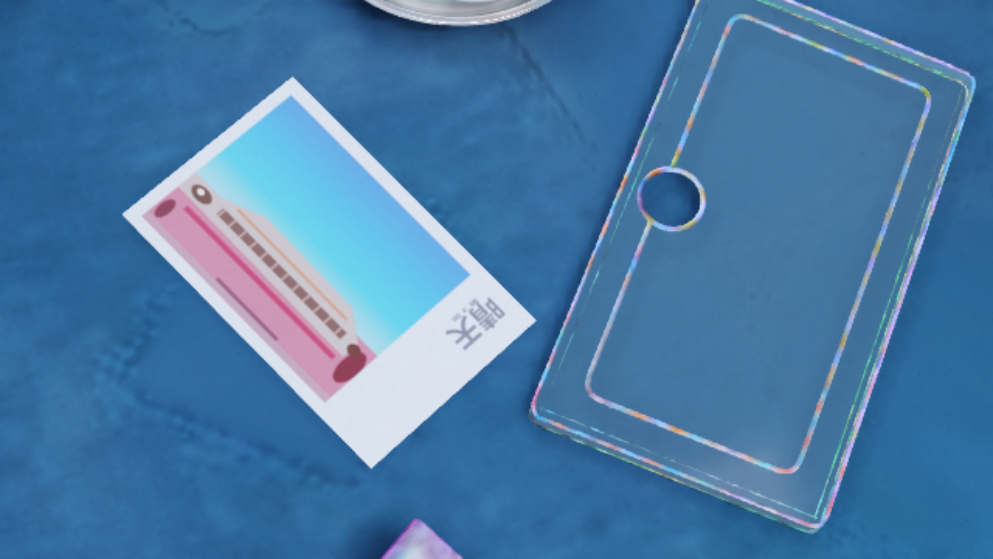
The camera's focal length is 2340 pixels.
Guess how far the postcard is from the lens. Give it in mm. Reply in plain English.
I'd say 902 millimeters.

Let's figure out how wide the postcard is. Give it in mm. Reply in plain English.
I'd put it at 87 millimeters.

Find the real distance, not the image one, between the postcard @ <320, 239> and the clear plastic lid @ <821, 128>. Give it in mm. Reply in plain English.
Straight line: 205 millimeters.

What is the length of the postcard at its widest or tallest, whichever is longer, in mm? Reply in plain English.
It's about 137 millimeters long.

